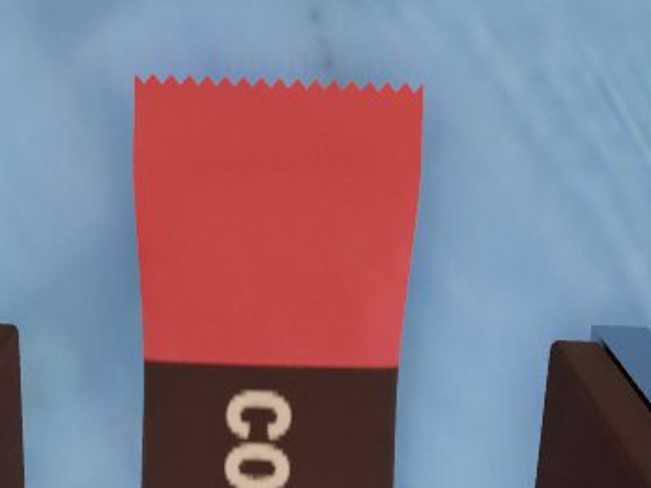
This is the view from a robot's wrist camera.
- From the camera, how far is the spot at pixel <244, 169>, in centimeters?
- It's roughly 9.3 cm from the lens.
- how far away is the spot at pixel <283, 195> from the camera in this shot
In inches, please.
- Somewhere near 3.7 in.
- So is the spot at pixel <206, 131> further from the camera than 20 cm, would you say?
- no
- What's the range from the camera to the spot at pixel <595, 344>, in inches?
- About 3.2 in.
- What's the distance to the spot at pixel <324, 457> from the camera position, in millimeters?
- 89 mm or so.
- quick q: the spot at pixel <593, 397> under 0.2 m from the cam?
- yes
